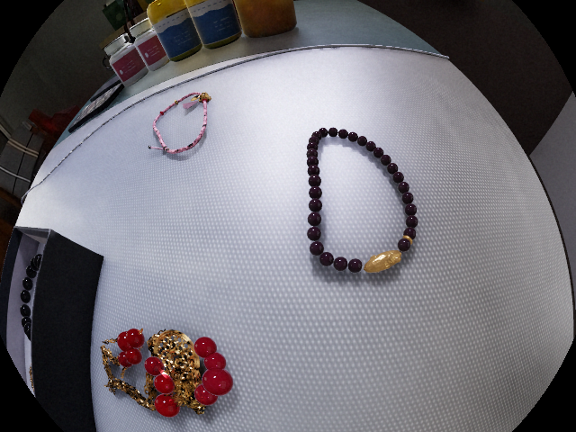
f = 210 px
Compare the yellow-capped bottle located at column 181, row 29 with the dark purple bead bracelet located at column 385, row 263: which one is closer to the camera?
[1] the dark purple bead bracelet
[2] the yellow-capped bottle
1
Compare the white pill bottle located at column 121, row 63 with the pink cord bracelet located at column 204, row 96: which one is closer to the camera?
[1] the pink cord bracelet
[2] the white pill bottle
1
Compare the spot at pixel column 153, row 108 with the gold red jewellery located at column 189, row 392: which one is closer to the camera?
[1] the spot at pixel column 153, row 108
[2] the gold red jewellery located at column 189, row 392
2
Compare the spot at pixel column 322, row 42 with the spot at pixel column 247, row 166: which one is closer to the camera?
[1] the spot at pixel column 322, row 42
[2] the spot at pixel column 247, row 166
2
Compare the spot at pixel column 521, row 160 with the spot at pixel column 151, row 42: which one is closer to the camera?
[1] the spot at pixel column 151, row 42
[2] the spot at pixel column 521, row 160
2
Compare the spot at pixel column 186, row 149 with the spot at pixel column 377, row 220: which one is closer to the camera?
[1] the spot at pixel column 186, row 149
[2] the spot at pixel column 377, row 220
2
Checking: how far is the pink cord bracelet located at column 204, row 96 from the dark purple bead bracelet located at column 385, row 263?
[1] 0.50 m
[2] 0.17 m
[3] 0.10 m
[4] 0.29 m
2
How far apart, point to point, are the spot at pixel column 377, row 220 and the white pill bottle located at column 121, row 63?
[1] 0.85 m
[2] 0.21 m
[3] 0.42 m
3
